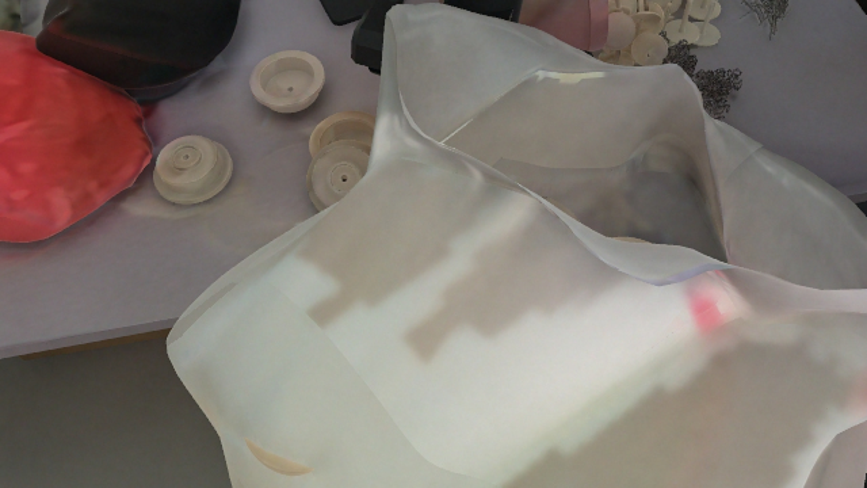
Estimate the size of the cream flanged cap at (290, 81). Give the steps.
Physical span: about 7.2 cm
Edges: (249, 81), (323, 81)
Span in pixels = 323 - 249 = 74 px
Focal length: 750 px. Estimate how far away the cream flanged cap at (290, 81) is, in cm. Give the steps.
Distance from the camera = focal length * physical span / span in pixels = 750 * 7.2 / 74 = 73.0 cm
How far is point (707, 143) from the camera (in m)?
0.51
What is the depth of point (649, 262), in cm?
32.0
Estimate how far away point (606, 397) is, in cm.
36.8
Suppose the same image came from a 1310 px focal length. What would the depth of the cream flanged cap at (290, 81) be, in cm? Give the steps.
Distance from the camera = focal length * physical span / span in pixels = 1310 * 7.2 / 74 = 127.5 cm
